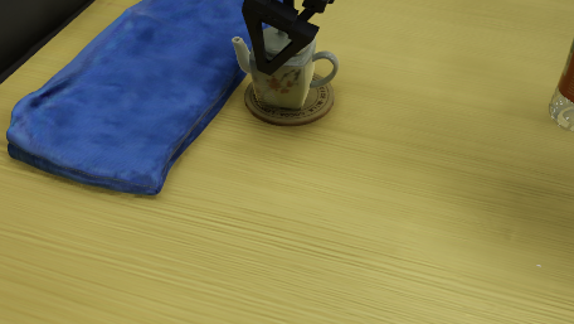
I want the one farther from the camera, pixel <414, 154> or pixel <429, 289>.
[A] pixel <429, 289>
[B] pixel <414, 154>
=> B
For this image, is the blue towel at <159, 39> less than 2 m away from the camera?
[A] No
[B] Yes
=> B
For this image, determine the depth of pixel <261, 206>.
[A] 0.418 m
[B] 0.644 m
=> B
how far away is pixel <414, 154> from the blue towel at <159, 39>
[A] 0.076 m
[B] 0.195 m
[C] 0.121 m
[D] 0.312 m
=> D
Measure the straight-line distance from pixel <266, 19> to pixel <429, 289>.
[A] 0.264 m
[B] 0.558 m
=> A
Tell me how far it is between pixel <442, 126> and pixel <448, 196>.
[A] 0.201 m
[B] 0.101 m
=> B
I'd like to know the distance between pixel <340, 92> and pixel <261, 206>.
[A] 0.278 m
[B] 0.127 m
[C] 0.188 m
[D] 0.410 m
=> C
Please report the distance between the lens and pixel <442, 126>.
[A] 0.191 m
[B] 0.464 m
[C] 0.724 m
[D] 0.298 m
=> C
